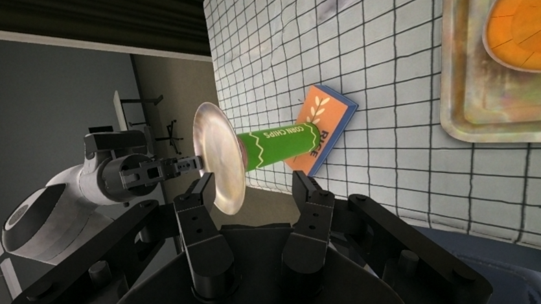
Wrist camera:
Q1. If the hand keeps moving straight where it points, how far until the fingertips are level with the round plate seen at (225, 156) (millimetres)?
A1. 82

Q2. Would the hand remain short of the green chips can seen at (263, 153) following a 80 mm forward move along its axis? True or false?
A2. true

Q3. side-to-side offset of the round plate from fingertips
Answer in millimetres.
A3. left 32

Q4. Find the gripper displacement, left-right and up-down in the camera view, that aligns it with the surface at (489, 73). Answer in millimetres.
A4. right 312; up 95

Q5. Lateral shift needed to align the end effector with the green chips can seen at (263, 153) (millimetres)?
A5. right 18

Q6. Pick whichever of the surface at (429, 0) and the surface at (315, 142) is closer to the fingertips.
A6. surface at (315, 142)

